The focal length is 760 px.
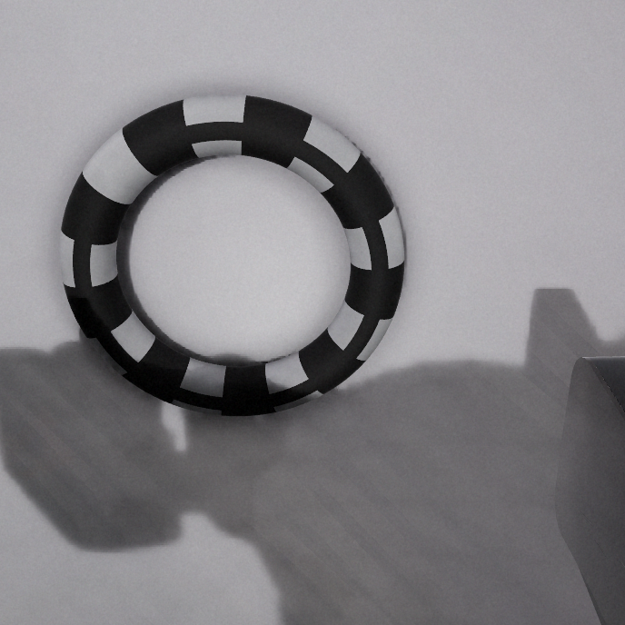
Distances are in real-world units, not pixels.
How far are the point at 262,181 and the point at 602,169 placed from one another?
0.060 metres

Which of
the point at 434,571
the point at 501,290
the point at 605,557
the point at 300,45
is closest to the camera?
the point at 605,557

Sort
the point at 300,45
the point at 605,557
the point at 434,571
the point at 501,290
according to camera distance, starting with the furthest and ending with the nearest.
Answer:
the point at 434,571 > the point at 501,290 > the point at 300,45 > the point at 605,557

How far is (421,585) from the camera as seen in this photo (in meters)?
0.177

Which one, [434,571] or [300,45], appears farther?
[434,571]

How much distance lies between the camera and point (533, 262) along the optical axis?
0.464ft

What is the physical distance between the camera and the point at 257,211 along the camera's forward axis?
0.136 metres

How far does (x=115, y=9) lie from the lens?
0.120 meters

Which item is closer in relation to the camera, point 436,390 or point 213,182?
point 213,182

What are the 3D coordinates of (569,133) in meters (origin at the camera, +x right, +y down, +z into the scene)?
(0.044, -0.031, 0.131)

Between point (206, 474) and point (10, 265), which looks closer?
point (10, 265)

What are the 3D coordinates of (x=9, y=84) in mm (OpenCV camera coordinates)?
(-50, -38, 125)

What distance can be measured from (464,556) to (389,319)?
0.069 meters

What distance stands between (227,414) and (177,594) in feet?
0.194

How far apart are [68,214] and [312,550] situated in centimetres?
9.3

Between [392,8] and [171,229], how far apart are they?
53 millimetres

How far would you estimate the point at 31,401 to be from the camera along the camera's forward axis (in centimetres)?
15.3

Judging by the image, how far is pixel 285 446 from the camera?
0.159m

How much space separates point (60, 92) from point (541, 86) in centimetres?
8.0

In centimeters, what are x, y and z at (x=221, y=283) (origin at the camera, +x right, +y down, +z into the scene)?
(-1.7, -0.5, 14.2)

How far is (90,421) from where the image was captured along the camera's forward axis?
155 millimetres

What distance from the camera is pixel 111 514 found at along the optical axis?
166 mm

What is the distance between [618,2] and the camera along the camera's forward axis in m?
0.121
